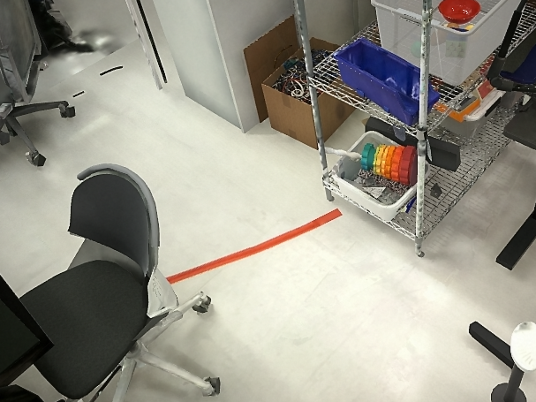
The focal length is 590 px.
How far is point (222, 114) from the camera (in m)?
3.148
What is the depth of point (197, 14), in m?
2.674
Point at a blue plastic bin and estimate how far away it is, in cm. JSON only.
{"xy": [356, 62], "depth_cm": 214.6}
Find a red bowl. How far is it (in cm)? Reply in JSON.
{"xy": [460, 13], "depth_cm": 235.5}
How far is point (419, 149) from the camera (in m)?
2.001
